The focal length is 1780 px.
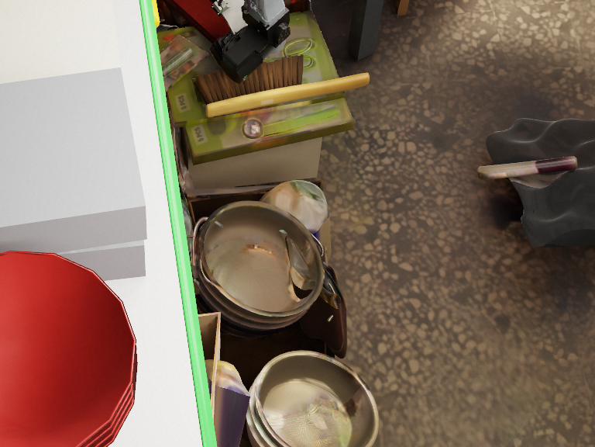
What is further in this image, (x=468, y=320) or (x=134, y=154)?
(x=468, y=320)

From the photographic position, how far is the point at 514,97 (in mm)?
3757

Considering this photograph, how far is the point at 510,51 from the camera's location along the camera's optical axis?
3.809 metres

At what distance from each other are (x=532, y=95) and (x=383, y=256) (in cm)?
50.6

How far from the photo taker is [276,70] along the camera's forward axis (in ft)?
11.310

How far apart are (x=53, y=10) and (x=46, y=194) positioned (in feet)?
0.883

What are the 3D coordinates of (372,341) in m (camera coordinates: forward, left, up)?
(3.480, -0.146, -0.229)

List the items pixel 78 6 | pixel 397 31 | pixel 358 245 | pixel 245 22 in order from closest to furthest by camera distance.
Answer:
pixel 78 6 → pixel 245 22 → pixel 358 245 → pixel 397 31

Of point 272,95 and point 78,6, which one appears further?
point 272,95

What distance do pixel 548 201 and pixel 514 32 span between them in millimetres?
504

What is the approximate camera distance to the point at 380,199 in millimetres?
3626

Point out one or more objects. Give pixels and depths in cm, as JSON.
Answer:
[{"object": "yellow wooden brush", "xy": [284, 77], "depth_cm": 344.3}, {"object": "peeler pack", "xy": [171, 55], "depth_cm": 348.3}, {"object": "green kitchen tool pack", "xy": [233, 130], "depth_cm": 343.2}]

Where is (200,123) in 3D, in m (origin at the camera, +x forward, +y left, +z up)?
(3.434, 0.187, 0.192)

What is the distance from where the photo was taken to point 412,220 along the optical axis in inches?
142.07

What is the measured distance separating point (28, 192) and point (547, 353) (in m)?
1.951

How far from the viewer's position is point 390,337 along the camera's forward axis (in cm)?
348.6

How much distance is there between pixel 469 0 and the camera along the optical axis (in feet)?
12.677

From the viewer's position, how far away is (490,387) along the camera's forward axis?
3449mm
